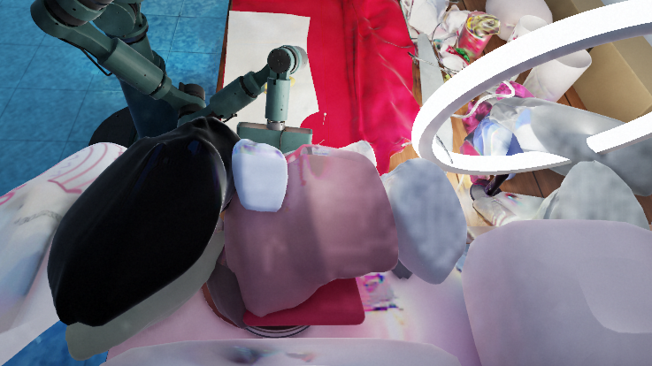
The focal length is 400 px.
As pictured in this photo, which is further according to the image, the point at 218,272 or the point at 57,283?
the point at 218,272

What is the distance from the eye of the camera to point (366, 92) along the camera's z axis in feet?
3.60

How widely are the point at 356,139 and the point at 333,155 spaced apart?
453 mm

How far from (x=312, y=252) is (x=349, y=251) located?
0.05 m

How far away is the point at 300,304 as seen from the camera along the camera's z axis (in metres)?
0.59

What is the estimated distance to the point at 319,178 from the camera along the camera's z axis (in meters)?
0.55

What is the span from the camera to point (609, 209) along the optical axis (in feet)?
2.50

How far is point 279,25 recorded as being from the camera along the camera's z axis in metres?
1.25

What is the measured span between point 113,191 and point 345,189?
0.29 meters

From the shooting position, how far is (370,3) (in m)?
1.29

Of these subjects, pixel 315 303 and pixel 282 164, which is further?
pixel 315 303

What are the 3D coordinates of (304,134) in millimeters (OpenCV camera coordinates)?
(-44, -98, 813)

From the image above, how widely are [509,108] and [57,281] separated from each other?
882 mm

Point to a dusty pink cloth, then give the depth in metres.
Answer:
(272, 265), 0.543 metres

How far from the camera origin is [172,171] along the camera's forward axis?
456mm

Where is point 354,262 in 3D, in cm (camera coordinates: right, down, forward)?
(3.8, 10.8, 56.4)

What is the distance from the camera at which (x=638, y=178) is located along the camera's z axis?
2.892 ft

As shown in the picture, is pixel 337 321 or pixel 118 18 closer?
pixel 337 321
